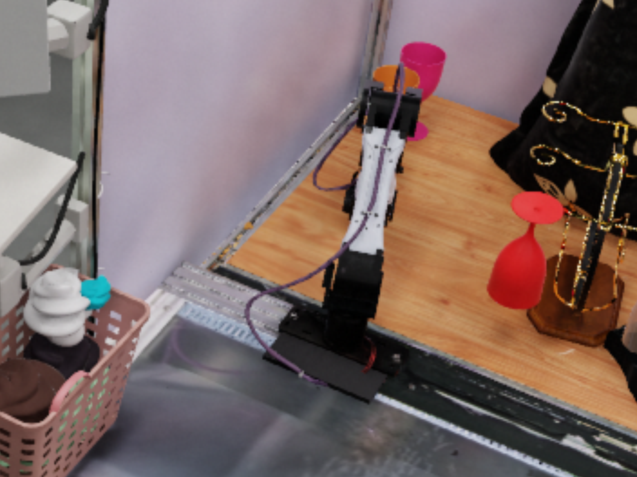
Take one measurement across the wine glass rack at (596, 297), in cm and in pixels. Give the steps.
Real size: about 35.4 cm
Edge pixels: (584, 344), (625, 123)
Apparent size = sqrt((625 - 584)^2 + (344 - 123)^2) = 225 px
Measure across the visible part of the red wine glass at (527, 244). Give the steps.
Real size: about 18.3 cm
Edge pixels: (509, 308), (542, 193)
Apparent size = sqrt((542 - 509)^2 + (308 - 193)^2) = 120 px
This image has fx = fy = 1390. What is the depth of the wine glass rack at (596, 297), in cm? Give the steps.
Depth = focal length * real size / apparent size = 1390 * 35.4 / 225 = 218.7 cm
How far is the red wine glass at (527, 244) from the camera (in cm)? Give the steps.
Depth = focal length * real size / apparent size = 1390 * 18.3 / 120 = 212.0 cm
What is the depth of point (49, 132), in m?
3.923
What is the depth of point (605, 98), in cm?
226.6
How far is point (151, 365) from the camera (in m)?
2.100
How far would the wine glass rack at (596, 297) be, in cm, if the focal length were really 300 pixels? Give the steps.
Depth = focal length * real size / apparent size = 300 * 35.4 / 225 = 47.2 cm
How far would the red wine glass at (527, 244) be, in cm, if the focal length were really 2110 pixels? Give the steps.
Depth = focal length * real size / apparent size = 2110 * 18.3 / 120 = 321.8 cm
